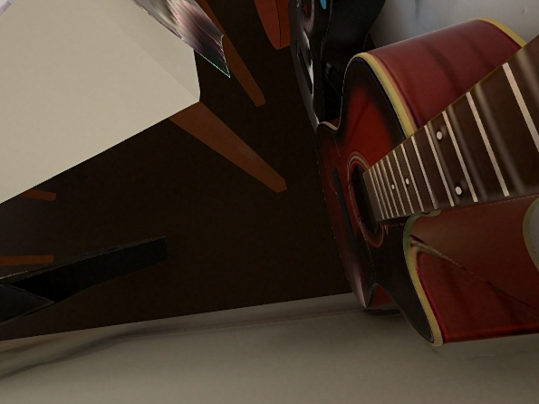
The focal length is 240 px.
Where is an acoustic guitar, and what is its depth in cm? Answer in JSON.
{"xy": [430, 198], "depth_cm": 15.7}
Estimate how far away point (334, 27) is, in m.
0.380
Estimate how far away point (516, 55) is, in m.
0.085
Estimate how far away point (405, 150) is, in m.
0.175
